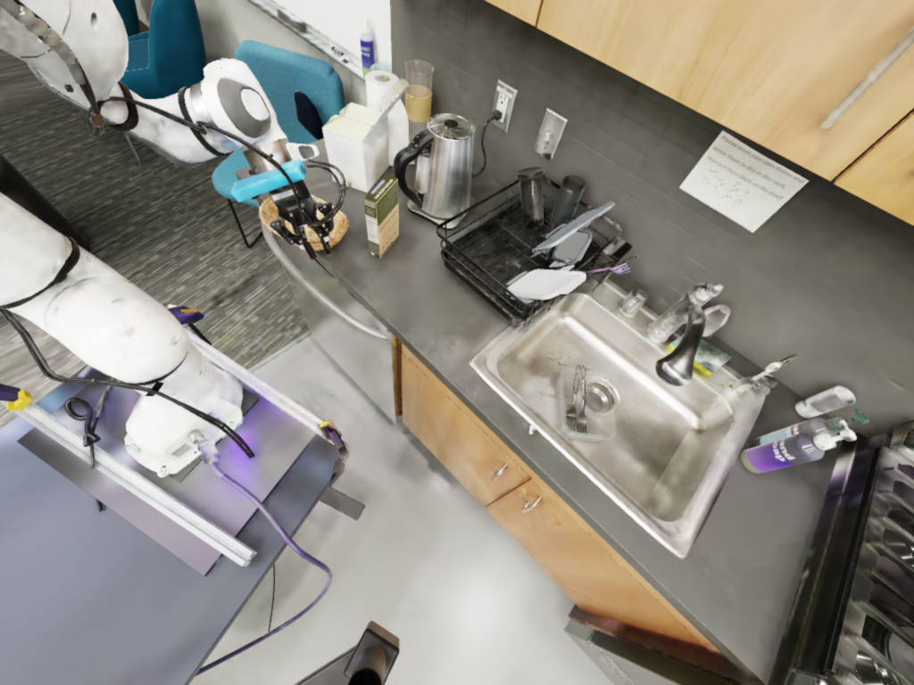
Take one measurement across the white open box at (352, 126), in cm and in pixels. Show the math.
Physical size ≈ 17.1 cm
Edge pixels: (328, 121), (389, 136)
Size in pixels = √((389 - 328)² + (136 - 121)²) = 63 px
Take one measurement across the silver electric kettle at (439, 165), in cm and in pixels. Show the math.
Physical size ≈ 20.2 cm
Edge pixels: (393, 160), (472, 169)
Size in pixels = √((472 - 393)² + (169 - 160)²) = 80 px
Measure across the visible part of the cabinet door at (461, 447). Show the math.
Physical size ≈ 45.5 cm
Edge pixels: (401, 389), (507, 492)
Size in pixels = √((507 - 401)² + (492 - 389)²) = 148 px
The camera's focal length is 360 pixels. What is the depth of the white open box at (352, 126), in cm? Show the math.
Distance = focal length · physical size / size in pixels = 360 · 17.1 / 63 = 97.7 cm
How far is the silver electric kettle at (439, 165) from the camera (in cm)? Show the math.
Distance = focal length · physical size / size in pixels = 360 · 20.2 / 80 = 90.9 cm
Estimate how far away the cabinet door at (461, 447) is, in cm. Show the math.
Distance = focal length · physical size / size in pixels = 360 · 45.5 / 148 = 110.7 cm
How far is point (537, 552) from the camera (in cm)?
119.9
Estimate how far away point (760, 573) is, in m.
0.68
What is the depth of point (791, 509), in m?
0.74
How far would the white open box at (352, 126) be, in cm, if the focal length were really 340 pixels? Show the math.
Distance = focal length · physical size / size in pixels = 340 · 17.1 / 63 = 92.3 cm
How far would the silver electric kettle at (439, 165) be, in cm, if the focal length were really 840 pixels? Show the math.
Distance = focal length · physical size / size in pixels = 840 · 20.2 / 80 = 212.1 cm
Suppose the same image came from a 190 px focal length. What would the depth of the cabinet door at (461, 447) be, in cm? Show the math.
Distance = focal length · physical size / size in pixels = 190 · 45.5 / 148 = 58.4 cm
